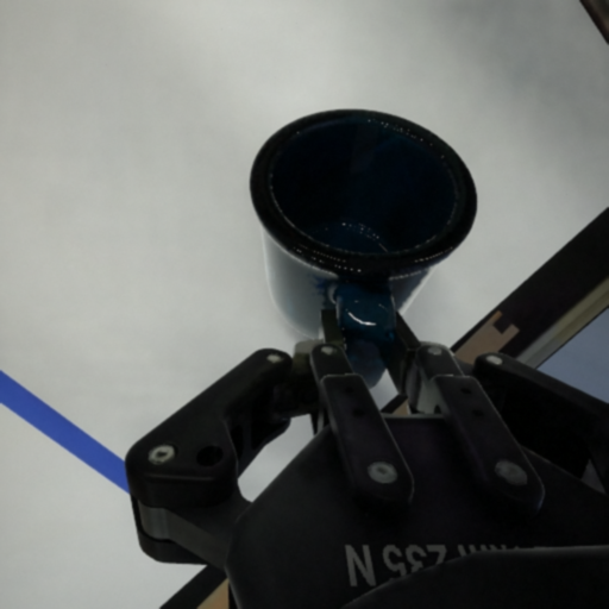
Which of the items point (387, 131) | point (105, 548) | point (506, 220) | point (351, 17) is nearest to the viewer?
point (387, 131)

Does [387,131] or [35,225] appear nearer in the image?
[387,131]

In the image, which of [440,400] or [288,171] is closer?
[440,400]

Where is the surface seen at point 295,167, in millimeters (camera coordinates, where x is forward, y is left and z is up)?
(195, 5, 74)

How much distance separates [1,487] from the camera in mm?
314

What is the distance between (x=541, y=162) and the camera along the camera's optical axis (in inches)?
10.86

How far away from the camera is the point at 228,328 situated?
0.959ft

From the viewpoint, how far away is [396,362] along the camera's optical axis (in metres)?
0.145

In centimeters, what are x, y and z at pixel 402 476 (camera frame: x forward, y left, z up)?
(6.8, -1.9, -3.3)

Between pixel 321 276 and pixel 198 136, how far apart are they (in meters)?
0.169

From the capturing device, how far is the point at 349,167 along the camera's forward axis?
212mm

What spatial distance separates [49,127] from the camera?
0.822 feet

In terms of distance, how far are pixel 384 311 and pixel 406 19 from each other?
22.7cm

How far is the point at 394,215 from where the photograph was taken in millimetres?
227

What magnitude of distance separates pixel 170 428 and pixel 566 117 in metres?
0.339

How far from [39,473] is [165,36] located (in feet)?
1.190

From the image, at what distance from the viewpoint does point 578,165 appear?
278mm

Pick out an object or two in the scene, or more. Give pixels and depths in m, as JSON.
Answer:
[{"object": "dark blue mug", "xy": [358, 244], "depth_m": 0.246}]
